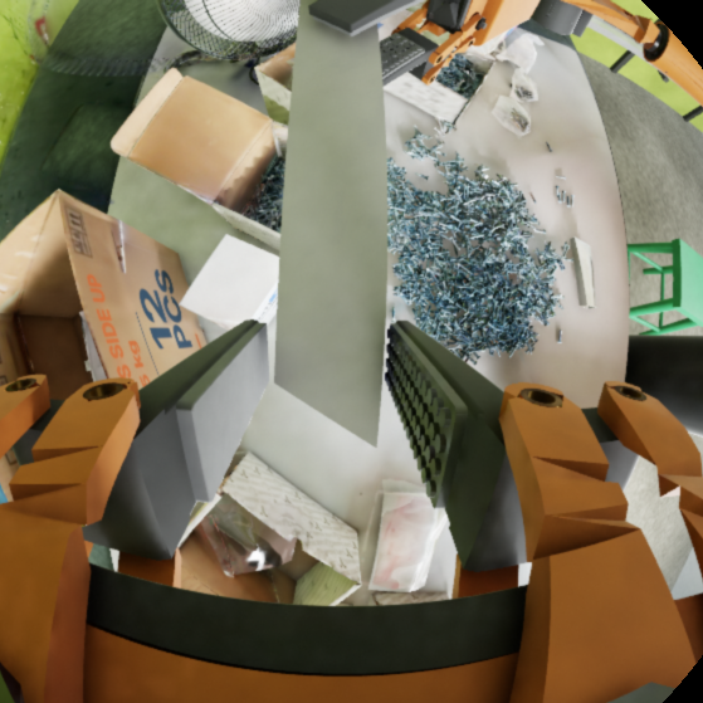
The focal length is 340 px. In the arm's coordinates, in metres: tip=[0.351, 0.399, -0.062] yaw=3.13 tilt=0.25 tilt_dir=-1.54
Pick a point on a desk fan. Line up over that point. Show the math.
Desk fan: at (211, 11)
Where the gripper would land: (328, 350)
Gap right in the image ≈ -0.132 m
Gap up in the image ≈ 0.392 m
Image right, in the arm's axes = (cos(yaw), sin(yaw)) = (cos(3.13), sin(3.13)) = (-1.000, 0.012)
Image up, in the arm's axes = (-sin(yaw), cos(yaw)) = (-0.012, -1.000)
Move = gap right × image right + gap up × image up = -0.132 × (-1.000, 0.012) + 0.392 × (-0.012, -1.000) = (0.127, -0.394) m
Goal = tip + move = (0.351, 0.399) + (0.127, -0.394) = (0.478, 0.005) m
Distance to move = √(0.127² + (-0.394)²) = 0.414 m
Lined up before moving (within 0.02 m)? 0.414 ≥ 0.02, so no
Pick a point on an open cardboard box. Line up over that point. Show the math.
Open cardboard box: at (176, 143)
Where the gripper would land: (328, 350)
Gap right in the image ≈ -0.167 m
Gap up in the image ≈ 0.220 m
Image right, in the arm's axes = (cos(yaw), sin(yaw)) = (cos(3.13), sin(3.13)) = (-1.000, 0.012)
Image up, in the arm's axes = (-sin(yaw), cos(yaw)) = (-0.012, -1.000)
Move = gap right × image right + gap up × image up = -0.167 × (-1.000, 0.012) + 0.220 × (-0.012, -1.000) = (0.164, -0.222) m
Goal = tip + move = (0.351, 0.399) + (0.164, -0.222) = (0.515, 0.177) m
Distance to move = √(0.164² + (-0.222)²) = 0.276 m
Lined up before moving (within 0.02 m)? 0.276 ≥ 0.02, so no
